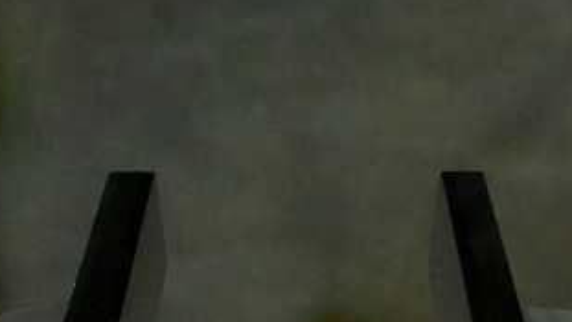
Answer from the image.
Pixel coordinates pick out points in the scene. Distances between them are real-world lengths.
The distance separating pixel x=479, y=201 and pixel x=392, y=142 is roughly 0.055 metres.
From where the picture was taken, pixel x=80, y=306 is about 0.110 metres away.
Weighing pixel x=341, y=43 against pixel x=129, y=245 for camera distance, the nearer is pixel x=129, y=245.
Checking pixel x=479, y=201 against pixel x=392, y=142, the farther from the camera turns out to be pixel x=392, y=142.
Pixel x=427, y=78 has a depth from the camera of 0.171 metres.
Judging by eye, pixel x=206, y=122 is 0.179 metres from the camera.
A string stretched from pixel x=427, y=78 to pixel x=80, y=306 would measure 0.090 metres.
